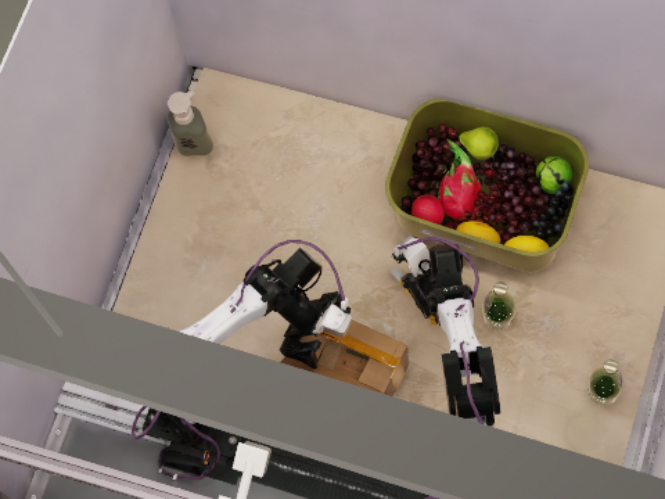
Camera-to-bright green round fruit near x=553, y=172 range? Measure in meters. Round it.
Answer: 3.5 metres.
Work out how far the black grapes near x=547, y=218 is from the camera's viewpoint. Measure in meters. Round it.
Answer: 3.6 metres.
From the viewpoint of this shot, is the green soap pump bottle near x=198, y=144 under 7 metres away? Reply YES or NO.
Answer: YES.
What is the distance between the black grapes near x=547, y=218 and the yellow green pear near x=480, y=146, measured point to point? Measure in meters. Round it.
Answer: 0.2 metres.
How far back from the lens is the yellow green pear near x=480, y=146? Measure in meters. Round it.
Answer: 3.5 metres.
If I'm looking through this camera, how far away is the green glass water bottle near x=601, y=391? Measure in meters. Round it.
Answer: 3.4 metres.
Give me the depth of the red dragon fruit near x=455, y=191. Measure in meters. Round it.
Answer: 3.5 metres.
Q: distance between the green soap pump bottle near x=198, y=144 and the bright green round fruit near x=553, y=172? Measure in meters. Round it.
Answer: 0.8 metres.
